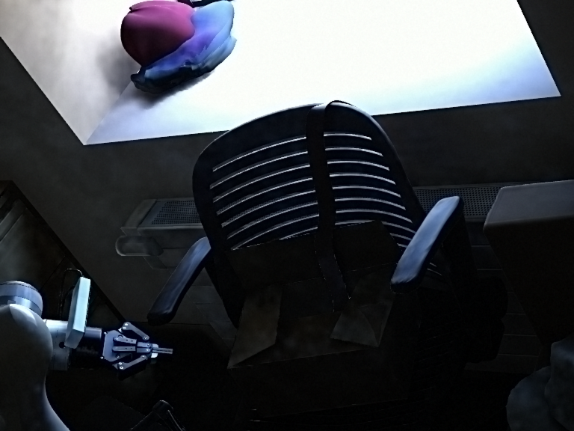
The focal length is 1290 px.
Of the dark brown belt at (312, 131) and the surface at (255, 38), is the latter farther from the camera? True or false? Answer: true
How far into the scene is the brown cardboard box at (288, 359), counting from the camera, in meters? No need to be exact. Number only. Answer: 2.3
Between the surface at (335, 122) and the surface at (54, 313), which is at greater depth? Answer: surface at (54, 313)
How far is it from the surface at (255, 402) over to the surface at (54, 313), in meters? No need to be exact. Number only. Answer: 0.9
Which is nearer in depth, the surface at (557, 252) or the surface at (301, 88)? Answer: surface at (557, 252)
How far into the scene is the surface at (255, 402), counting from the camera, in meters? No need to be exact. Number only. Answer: 2.4
